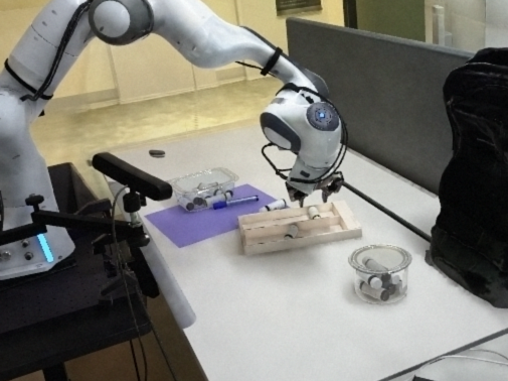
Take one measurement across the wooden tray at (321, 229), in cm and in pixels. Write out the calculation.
True span ≈ 28.8 cm
Edge pixels: (240, 235), (355, 218)
Span in pixels = √((355 − 240)² + (235 − 218)²) = 116 px
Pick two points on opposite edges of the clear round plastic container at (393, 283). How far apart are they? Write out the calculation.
True span ≈ 10.8 cm
Edge pixels: (355, 288), (407, 277)
Span in pixels = √((407 − 355)² + (288 − 277)²) = 53 px
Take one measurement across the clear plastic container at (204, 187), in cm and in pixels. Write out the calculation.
True span ≈ 17.7 cm
Edge pixels: (176, 197), (237, 180)
Span in pixels = √((237 − 176)² + (197 − 180)²) = 63 px
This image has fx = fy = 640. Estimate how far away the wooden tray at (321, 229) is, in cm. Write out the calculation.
Depth = focal length × true span ÷ span in pixels = 640 × 28.8 ÷ 116 = 158.9 cm
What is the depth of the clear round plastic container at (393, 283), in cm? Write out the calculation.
Depth = focal length × true span ÷ span in pixels = 640 × 10.8 ÷ 53 = 130.4 cm
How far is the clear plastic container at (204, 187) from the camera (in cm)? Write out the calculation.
Depth = focal length × true span ÷ span in pixels = 640 × 17.7 ÷ 63 = 179.8 cm
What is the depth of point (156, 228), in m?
1.699
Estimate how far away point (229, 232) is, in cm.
164.0
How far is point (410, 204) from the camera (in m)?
1.713
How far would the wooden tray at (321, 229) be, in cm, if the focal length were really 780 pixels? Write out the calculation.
Depth = focal length × true span ÷ span in pixels = 780 × 28.8 ÷ 116 = 193.7 cm
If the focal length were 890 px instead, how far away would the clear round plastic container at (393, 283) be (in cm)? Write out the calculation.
Depth = focal length × true span ÷ span in pixels = 890 × 10.8 ÷ 53 = 181.4 cm
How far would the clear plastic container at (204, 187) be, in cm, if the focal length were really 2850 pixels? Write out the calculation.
Depth = focal length × true span ÷ span in pixels = 2850 × 17.7 ÷ 63 = 800.7 cm
